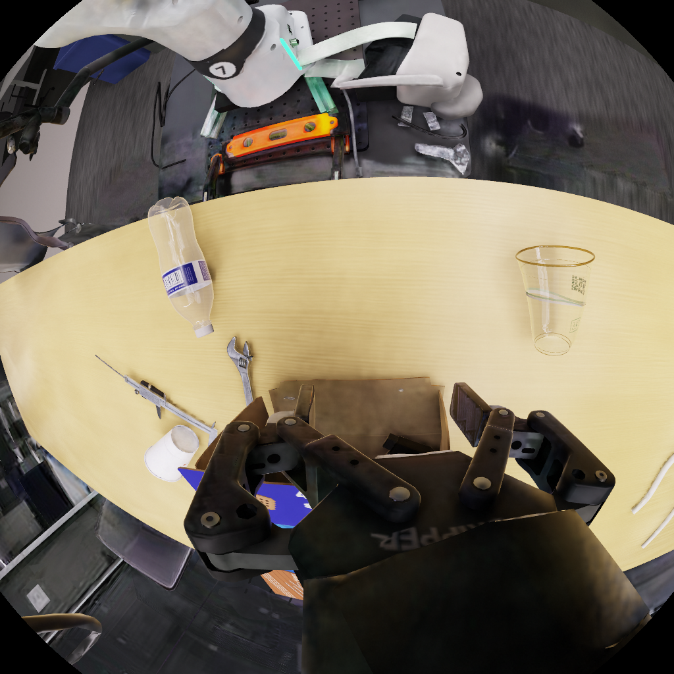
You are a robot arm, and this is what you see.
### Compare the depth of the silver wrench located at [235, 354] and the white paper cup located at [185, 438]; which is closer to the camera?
the silver wrench

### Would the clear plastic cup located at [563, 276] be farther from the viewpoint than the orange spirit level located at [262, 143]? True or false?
false

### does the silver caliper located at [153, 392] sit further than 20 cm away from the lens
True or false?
true

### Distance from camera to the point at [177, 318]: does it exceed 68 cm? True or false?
false

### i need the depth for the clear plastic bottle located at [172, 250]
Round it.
32 cm

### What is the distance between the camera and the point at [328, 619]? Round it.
3 cm

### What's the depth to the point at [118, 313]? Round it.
46 cm

